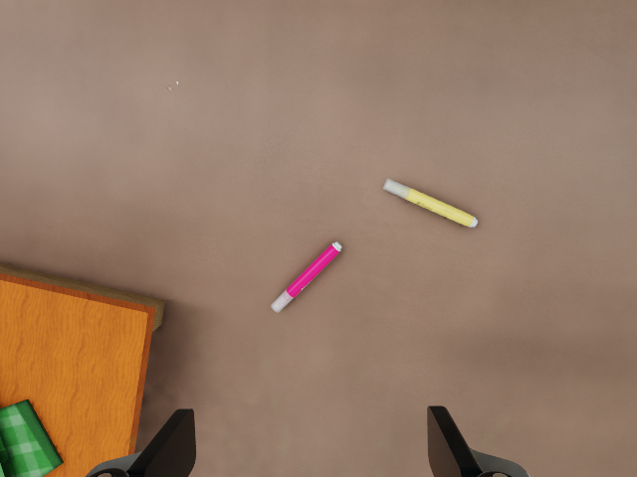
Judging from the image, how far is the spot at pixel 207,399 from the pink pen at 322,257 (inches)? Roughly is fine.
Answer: about 12in
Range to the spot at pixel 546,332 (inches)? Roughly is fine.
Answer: about 22in
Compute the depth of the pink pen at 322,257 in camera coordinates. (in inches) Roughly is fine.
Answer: about 21in
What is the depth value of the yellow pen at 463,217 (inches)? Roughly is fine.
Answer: about 21in
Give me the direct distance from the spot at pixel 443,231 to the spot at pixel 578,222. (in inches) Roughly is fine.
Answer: about 7in
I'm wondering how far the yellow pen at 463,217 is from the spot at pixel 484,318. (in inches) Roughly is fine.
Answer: about 6in
